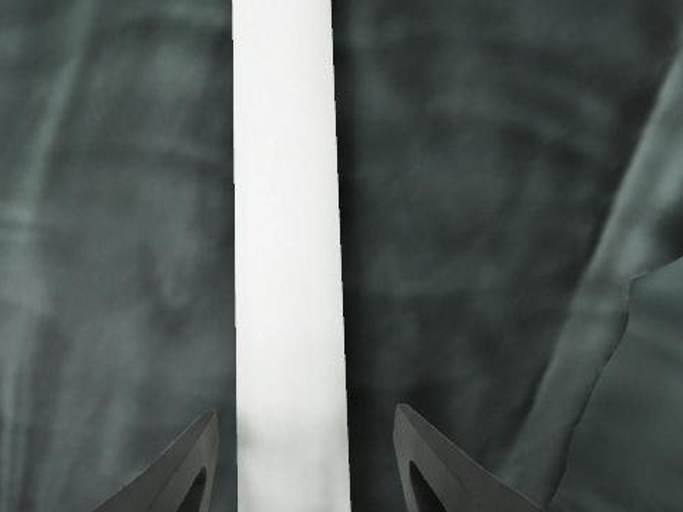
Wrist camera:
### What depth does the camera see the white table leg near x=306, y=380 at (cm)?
9.0 cm

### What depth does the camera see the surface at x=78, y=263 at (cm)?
11.0 cm

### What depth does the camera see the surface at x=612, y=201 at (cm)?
14.0 cm

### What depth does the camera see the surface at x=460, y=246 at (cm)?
13.2 cm

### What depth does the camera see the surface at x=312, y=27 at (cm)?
9.2 cm

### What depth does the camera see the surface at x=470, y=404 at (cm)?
13.7 cm

